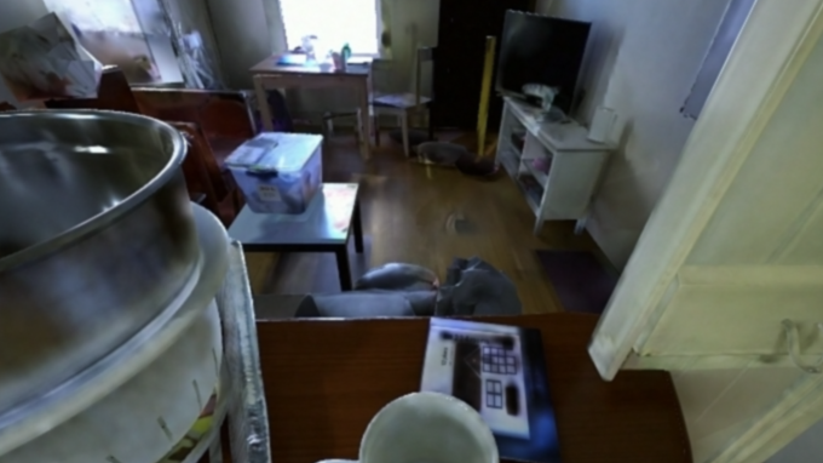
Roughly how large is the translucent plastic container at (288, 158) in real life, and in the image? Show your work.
Physical size ≈ 46.7 cm
Edges: (232, 172), (321, 174)
Size in the image = √((321 - 232)² + (174 - 172)²) = 89 px
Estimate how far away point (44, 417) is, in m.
0.160
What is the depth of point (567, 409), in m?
0.358
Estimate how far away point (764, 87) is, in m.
0.214
